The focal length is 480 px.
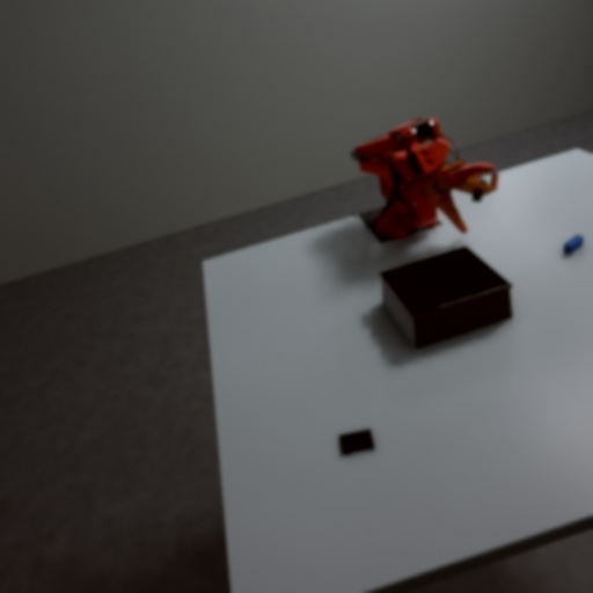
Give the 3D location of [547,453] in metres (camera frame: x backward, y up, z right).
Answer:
(-0.456, -0.149, 0.238)

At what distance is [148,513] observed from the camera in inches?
53.78

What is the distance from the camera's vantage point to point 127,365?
194.8cm

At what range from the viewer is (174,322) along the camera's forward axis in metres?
2.126

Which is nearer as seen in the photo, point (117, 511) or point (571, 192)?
point (571, 192)

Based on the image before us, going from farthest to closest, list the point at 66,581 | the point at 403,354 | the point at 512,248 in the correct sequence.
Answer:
the point at 66,581, the point at 512,248, the point at 403,354

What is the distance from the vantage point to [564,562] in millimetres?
1039

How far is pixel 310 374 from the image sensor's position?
61.1 cm

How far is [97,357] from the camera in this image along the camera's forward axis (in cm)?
204.1

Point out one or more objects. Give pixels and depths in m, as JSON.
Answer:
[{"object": "dark red block", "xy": [480, 291], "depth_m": 0.664}]

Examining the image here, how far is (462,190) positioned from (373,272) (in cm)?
18.7

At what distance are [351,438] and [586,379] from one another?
259 mm

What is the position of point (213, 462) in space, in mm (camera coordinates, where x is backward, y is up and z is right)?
(-1461, -505, -252)

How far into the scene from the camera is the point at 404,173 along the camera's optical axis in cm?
74.3

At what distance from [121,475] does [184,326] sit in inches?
28.76

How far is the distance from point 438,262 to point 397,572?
1.353 feet

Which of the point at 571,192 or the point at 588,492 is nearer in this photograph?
the point at 588,492

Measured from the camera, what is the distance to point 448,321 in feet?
1.949
